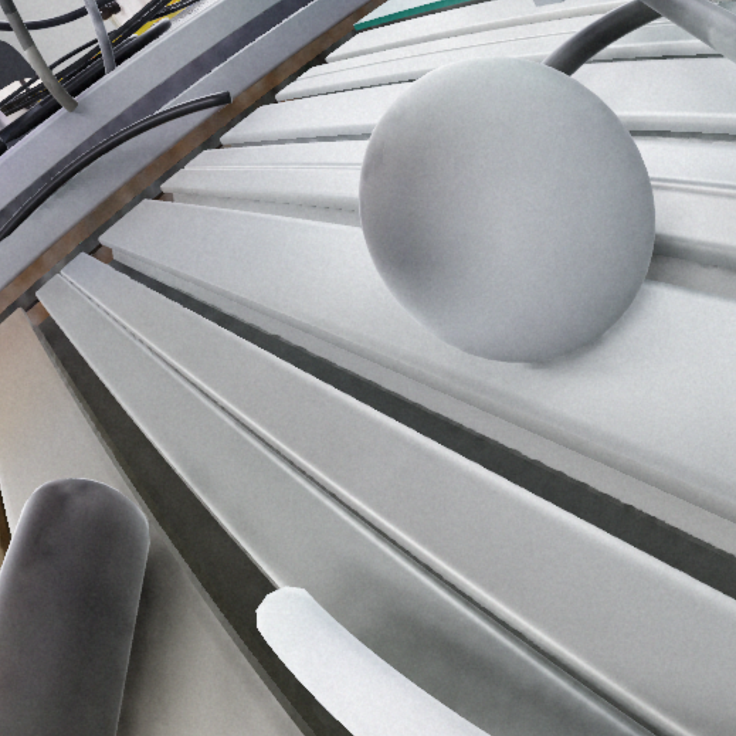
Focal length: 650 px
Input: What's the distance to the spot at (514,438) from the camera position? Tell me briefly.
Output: About 7.5 centimeters from the camera.
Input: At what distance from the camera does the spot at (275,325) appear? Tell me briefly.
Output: 11.9 centimeters, roughly.
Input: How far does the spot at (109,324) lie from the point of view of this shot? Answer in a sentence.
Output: The spot at (109,324) sits about 14.1 centimeters away.
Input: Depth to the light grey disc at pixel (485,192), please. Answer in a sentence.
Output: It's about 5.3 centimeters away.
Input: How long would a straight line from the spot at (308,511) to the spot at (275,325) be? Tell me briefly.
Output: Looks like 5.5 centimeters.
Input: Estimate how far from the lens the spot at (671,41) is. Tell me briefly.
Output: Estimated at 10.9 centimeters.
